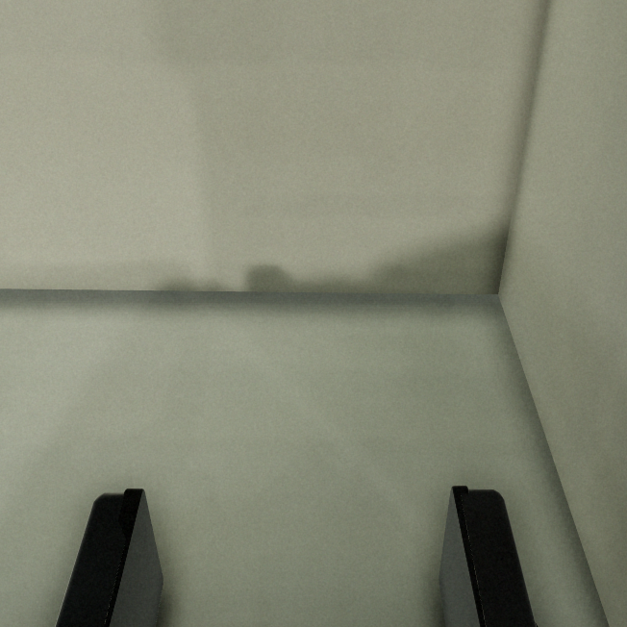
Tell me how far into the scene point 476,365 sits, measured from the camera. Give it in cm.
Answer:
Somewhere near 17.1cm.
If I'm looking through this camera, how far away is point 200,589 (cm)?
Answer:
Roughly 12.3cm from the viewpoint.
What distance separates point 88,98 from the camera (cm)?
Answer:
I'd say 16.2cm.
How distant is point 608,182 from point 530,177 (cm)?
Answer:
They're about 4.4cm apart.
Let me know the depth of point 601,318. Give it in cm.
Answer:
Maybe 11.8cm.
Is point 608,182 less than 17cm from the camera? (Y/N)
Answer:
Y
